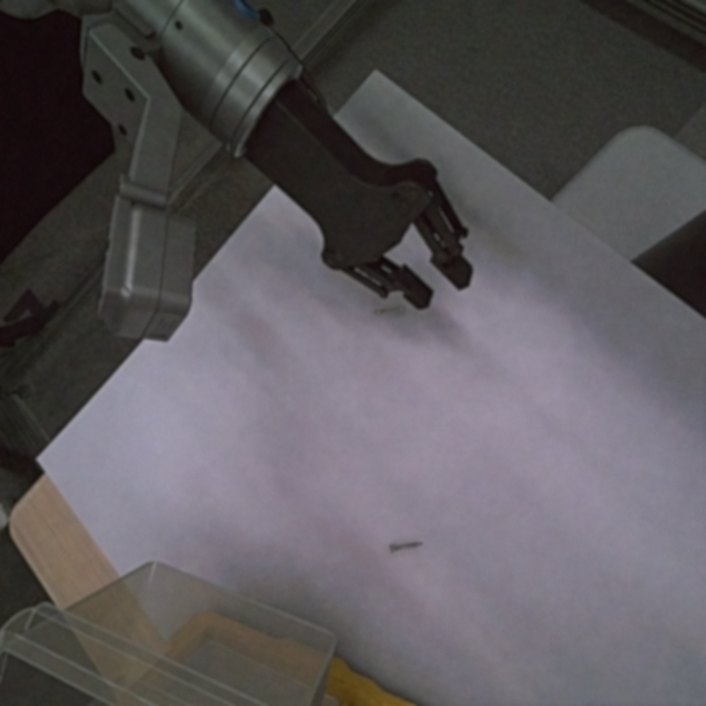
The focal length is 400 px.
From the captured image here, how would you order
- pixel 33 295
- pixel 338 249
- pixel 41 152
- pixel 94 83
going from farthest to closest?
pixel 33 295 > pixel 41 152 > pixel 338 249 > pixel 94 83

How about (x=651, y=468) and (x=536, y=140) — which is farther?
(x=536, y=140)

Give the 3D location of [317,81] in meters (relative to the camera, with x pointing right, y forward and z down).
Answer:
(-0.109, 1.217, -0.831)

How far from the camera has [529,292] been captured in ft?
1.000

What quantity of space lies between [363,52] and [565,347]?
1.269 m

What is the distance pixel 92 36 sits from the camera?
0.153m

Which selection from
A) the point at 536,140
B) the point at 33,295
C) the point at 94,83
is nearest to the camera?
the point at 94,83

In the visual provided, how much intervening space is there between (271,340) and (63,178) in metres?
1.482

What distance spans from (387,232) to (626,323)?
0.193m

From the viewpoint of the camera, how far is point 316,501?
330 mm

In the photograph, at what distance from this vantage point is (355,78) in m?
1.187

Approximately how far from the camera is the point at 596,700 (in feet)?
0.899

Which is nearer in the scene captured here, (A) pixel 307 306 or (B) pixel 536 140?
(A) pixel 307 306

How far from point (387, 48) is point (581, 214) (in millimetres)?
825

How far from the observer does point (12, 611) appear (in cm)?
132.7

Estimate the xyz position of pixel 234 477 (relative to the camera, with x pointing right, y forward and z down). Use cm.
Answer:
(-10.3, 34.8, 10.9)

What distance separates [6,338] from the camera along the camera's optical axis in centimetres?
115.5

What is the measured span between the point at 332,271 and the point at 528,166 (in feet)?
3.109

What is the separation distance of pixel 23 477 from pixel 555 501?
1.699m

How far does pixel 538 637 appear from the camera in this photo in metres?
0.285

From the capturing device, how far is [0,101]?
1098 mm

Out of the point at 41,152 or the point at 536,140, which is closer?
the point at 536,140

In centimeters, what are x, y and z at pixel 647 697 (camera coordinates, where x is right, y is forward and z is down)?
(19.8, 26.7, 23.1)
